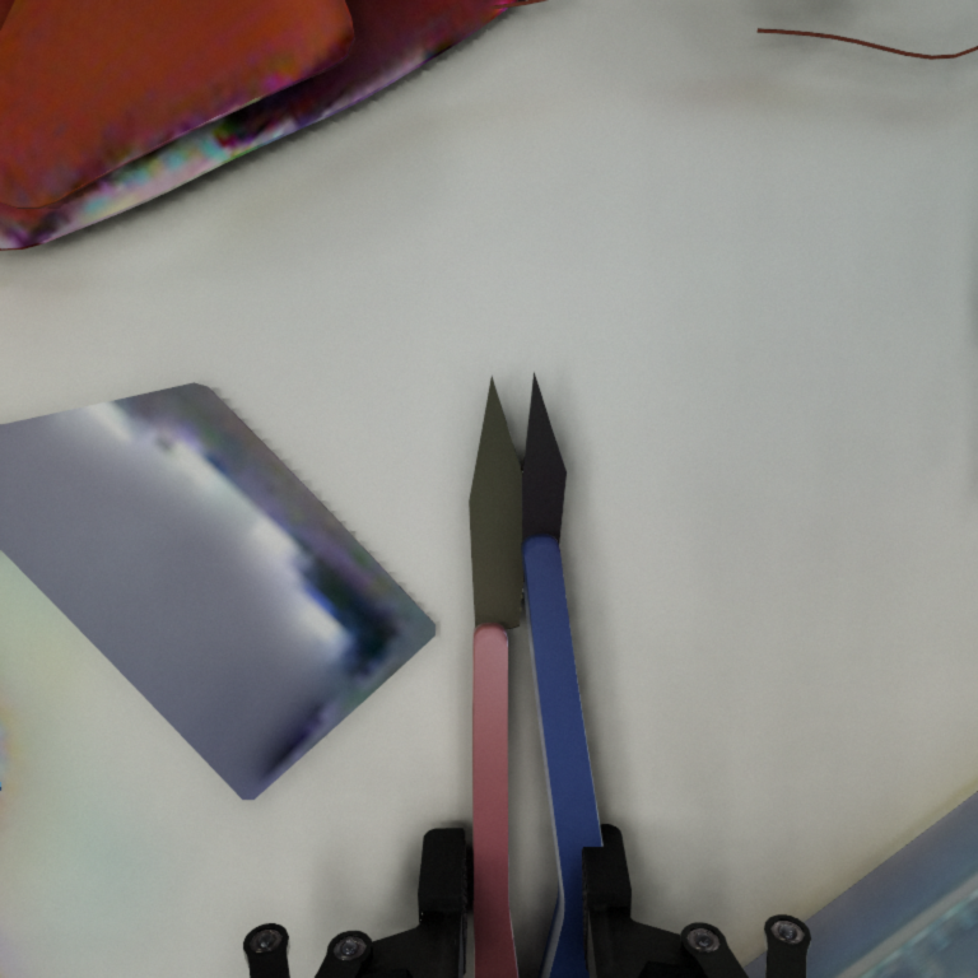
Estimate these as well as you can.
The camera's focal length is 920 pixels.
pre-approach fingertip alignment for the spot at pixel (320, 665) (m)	left: 0.040, up: 0.037
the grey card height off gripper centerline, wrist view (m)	up: 0.059
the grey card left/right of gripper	left
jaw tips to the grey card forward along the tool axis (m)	0.023
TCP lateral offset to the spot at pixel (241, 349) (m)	left: 0.056
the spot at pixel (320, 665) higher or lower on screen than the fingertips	higher
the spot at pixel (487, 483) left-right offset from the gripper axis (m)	left: 0.007
